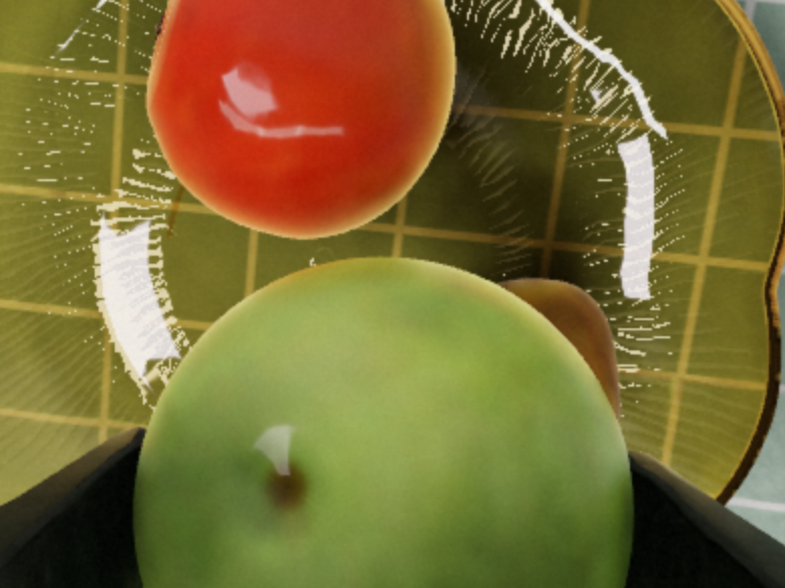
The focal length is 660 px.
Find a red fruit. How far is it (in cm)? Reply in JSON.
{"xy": [264, 113], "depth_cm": 13.1}
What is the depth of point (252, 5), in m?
0.127
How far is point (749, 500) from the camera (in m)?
0.214
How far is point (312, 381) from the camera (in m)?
0.083
